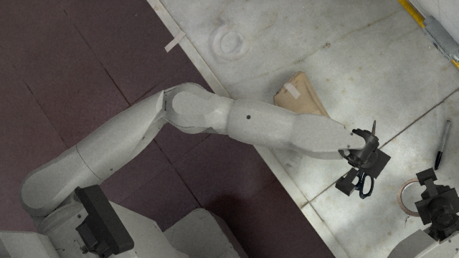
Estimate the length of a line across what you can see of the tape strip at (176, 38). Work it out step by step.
Real size: about 7.3 cm
Endpoints: (166, 50), (183, 32)
Apparent size = sqrt((183 - 166)^2 + (50 - 32)^2) = 25 px
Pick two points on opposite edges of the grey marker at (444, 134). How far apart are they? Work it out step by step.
Real size: about 8.5 cm
Endpoints: (440, 151), (449, 120)
Apparent size = sqrt((449 - 440)^2 + (151 - 120)^2) = 32 px
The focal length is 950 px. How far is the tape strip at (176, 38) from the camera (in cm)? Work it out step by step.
Depth = focal length * real size / apparent size = 950 * 7.3 / 25 = 277.4 cm
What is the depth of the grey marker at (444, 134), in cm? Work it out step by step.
Depth = focal length * real size / apparent size = 950 * 8.5 / 32 = 252.3 cm
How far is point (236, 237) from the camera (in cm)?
350.5
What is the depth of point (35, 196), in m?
2.33
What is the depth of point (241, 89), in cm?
266.4
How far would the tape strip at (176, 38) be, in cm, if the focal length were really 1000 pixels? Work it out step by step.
Depth = focal length * real size / apparent size = 1000 * 7.3 / 25 = 292.0 cm
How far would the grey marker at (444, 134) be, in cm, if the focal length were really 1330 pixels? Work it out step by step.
Depth = focal length * real size / apparent size = 1330 * 8.5 / 32 = 353.3 cm
